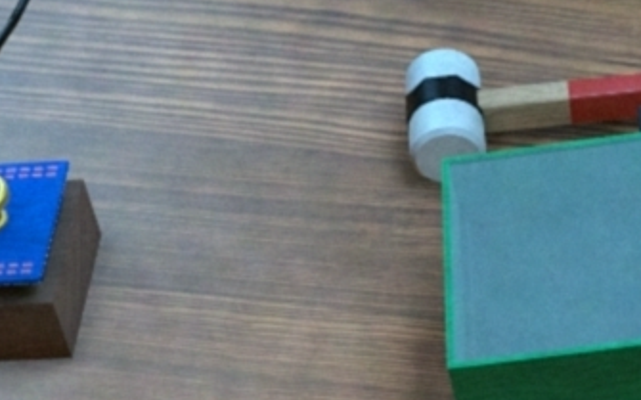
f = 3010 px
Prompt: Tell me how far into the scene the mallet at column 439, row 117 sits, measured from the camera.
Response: about 5.5 feet

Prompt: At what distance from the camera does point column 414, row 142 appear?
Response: about 5.5 feet

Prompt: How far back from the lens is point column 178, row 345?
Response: about 5.4 feet

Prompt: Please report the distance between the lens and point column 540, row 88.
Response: about 5.5 feet

